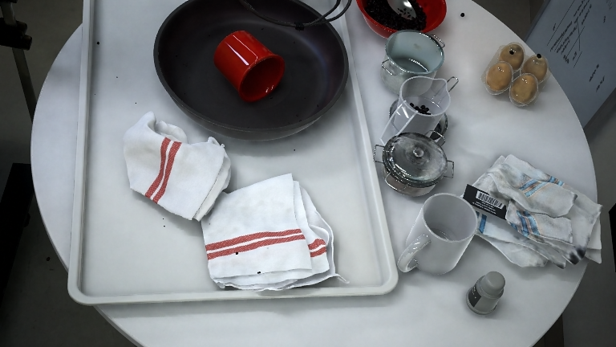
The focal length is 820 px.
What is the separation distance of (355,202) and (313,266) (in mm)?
148

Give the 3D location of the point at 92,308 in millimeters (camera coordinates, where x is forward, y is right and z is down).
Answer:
(1870, -493, 309)

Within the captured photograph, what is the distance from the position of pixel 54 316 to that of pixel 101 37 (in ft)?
2.522

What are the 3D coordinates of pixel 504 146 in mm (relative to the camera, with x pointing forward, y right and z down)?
(1358, 327, -45)

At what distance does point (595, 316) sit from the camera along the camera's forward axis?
1755 mm

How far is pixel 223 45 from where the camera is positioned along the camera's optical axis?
4.231 feet

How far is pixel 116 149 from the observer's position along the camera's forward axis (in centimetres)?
123.5

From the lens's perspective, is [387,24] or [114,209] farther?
[387,24]

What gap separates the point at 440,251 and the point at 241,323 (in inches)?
11.52

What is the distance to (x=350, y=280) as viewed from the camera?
1.164 m

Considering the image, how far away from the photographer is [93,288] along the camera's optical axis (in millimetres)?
1100

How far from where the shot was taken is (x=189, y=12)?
4.477ft

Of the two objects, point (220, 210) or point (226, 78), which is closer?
point (220, 210)

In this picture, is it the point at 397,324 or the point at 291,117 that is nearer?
the point at 397,324

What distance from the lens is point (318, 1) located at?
4.870 ft

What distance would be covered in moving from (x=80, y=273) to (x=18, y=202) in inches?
34.43

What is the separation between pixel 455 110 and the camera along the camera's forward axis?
1388mm
